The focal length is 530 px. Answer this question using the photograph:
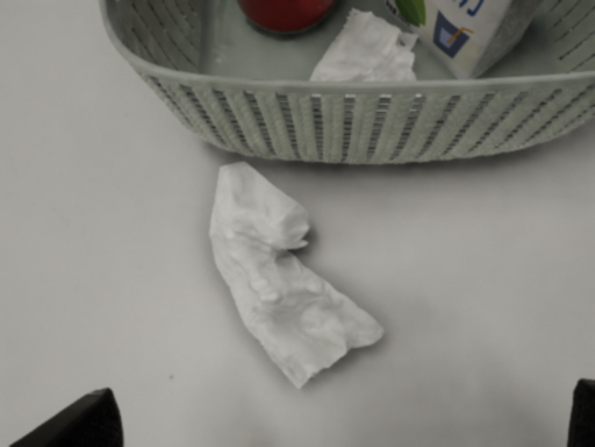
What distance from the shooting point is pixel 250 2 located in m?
0.260

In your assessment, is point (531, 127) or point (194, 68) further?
point (194, 68)

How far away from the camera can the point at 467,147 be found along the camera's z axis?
8.72 inches

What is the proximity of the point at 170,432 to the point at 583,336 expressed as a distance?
0.188 metres

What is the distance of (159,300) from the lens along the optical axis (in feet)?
0.814

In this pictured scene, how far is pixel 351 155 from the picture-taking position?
231 mm

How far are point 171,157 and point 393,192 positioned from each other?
0.113 meters

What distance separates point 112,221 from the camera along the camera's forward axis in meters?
0.260

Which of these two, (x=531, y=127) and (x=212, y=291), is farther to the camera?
(x=212, y=291)

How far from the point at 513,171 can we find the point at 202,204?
6.03 inches

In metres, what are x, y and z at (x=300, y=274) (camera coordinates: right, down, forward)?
(0.001, 0.023, 0.240)

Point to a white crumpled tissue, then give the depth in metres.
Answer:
(243, 217), 0.224 metres

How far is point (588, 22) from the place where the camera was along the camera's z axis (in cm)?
24.3

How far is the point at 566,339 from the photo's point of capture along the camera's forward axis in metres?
0.235

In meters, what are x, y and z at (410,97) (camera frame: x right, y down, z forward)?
(0.038, -0.042, 0.176)

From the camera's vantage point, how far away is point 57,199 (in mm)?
265

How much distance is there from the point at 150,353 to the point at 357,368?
0.094m

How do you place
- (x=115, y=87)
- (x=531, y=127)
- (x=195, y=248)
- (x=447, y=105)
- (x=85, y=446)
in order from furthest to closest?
1. (x=115, y=87)
2. (x=195, y=248)
3. (x=531, y=127)
4. (x=447, y=105)
5. (x=85, y=446)
